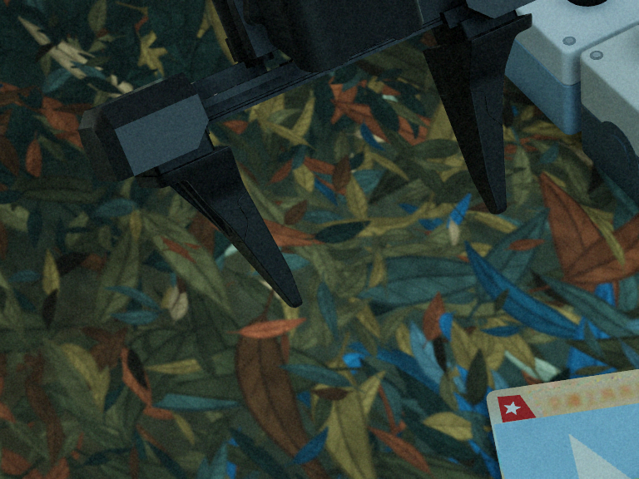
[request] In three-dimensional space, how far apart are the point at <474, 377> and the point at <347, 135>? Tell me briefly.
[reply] The distance is about 19.0 cm.
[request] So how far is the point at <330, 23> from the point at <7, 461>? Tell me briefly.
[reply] Around 36.8 cm.
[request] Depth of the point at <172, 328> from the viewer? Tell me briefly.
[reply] It's 97.0 cm away.
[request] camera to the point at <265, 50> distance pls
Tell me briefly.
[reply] Around 69.2 cm.
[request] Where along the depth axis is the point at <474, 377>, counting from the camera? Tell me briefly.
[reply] I'd say 92.7 cm.
